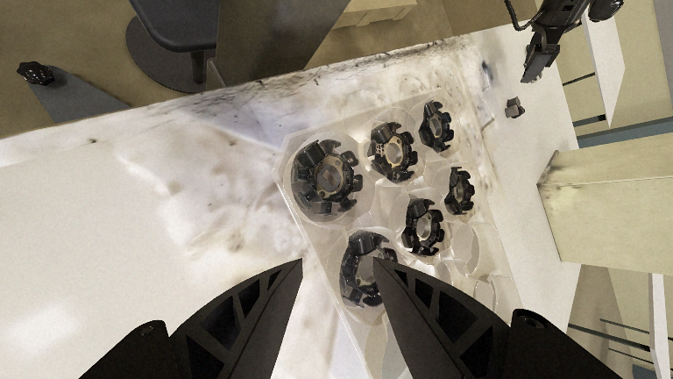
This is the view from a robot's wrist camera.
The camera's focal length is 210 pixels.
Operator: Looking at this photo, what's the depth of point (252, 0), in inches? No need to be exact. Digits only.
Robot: 9
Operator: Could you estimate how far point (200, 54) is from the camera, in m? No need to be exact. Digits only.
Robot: 0.75
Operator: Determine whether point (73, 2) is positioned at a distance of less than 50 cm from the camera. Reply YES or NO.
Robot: NO
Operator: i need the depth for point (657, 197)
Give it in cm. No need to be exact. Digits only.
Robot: 48
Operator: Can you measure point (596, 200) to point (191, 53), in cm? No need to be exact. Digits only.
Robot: 131
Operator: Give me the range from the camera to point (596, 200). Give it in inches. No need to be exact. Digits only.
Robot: 22
